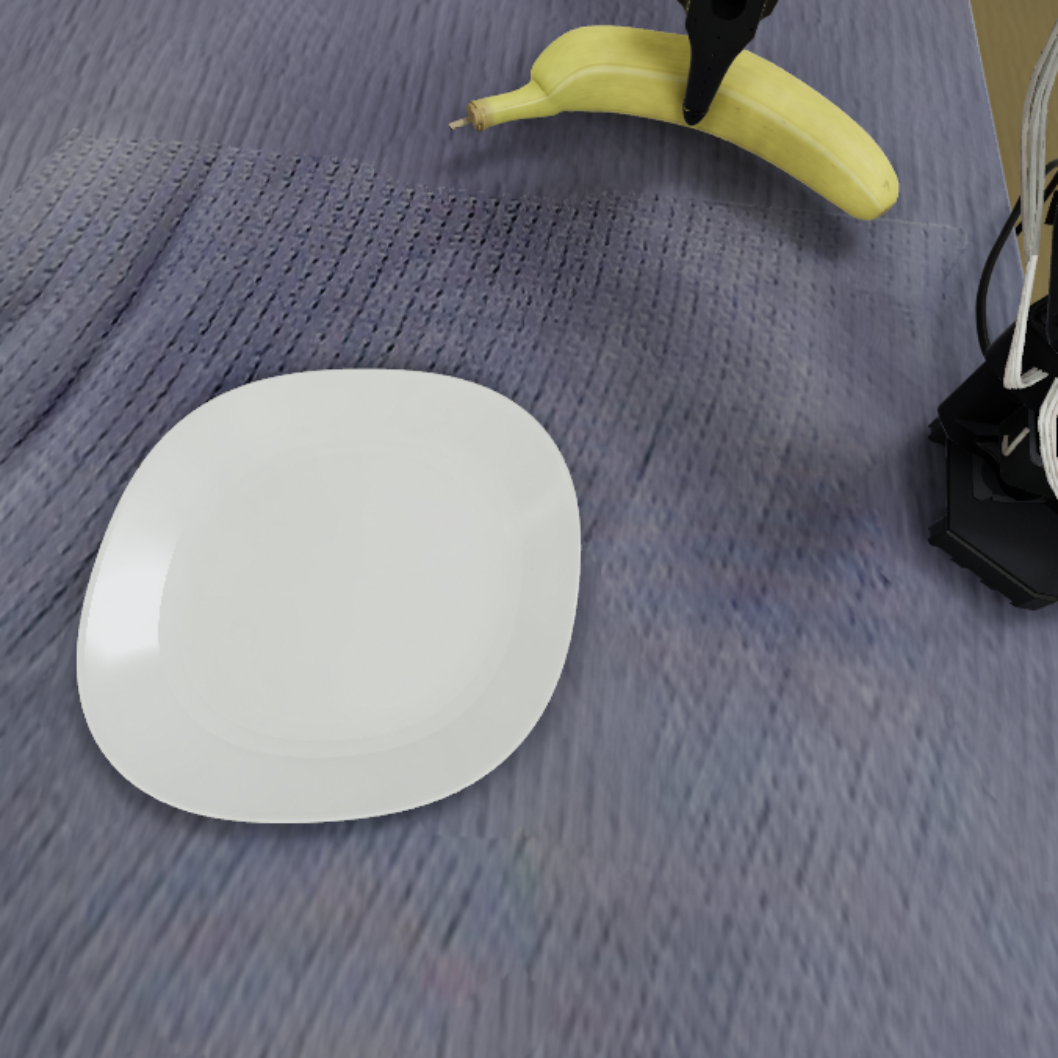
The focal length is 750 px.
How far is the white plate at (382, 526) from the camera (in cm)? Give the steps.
Physical span ~ 20.2 cm
Edge pixels: (84, 596), (577, 596)
Apparent span = 577 - 84 = 493 px
Depth = focal length * physical span / apparent span = 750 * 20.2 / 493 = 30.7 cm
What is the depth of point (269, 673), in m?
0.314
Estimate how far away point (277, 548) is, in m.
0.334
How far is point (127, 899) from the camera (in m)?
0.285
